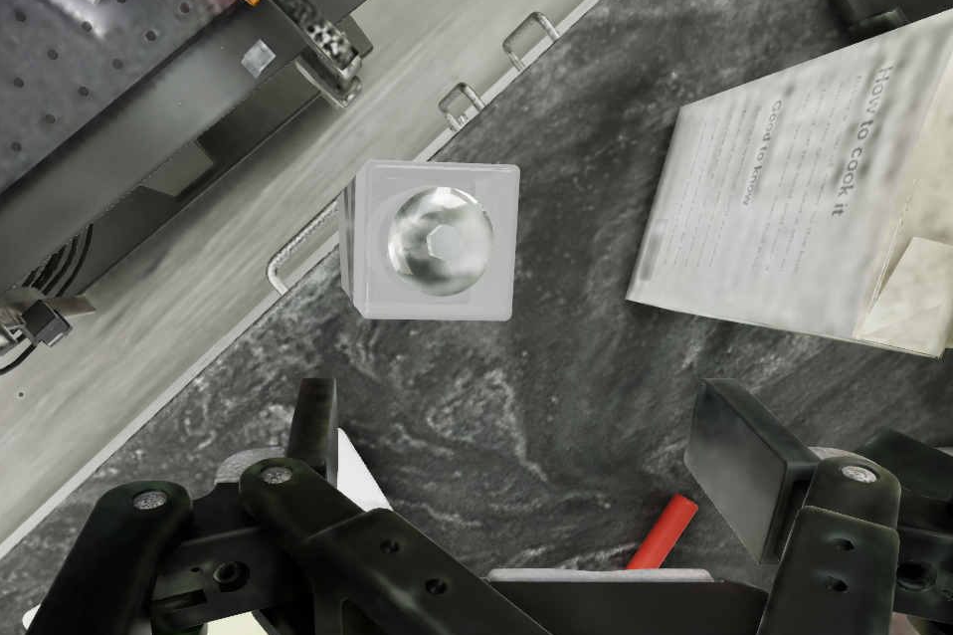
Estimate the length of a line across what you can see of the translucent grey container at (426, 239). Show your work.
Physical span ≈ 4.4 cm
Endpoints: (423, 319), (429, 162)
Span in the image = √((429 - 423)² + (319 - 162)²) = 157 px
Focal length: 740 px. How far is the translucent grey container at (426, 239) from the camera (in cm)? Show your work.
Distance from the camera = focal length × physical span / span in the image = 740 × 4.4 / 157 = 20.7 cm
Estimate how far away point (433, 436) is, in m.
0.38
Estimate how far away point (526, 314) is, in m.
0.37
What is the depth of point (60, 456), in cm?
122.8
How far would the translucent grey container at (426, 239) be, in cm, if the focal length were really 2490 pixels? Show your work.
Distance from the camera = focal length × physical span / span in the image = 2490 × 4.4 / 157 = 69.8 cm
